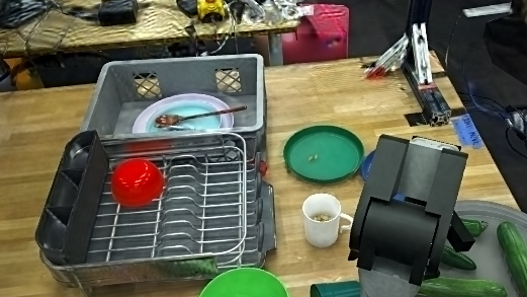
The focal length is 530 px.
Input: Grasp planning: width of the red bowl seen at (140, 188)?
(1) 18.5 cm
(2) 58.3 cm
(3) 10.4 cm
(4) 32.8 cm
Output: (3)
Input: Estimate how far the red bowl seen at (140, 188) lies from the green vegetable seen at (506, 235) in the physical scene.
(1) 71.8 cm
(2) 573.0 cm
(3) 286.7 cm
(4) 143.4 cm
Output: (1)
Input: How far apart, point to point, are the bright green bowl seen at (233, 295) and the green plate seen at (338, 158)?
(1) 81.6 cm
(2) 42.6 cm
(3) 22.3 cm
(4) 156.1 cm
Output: (2)
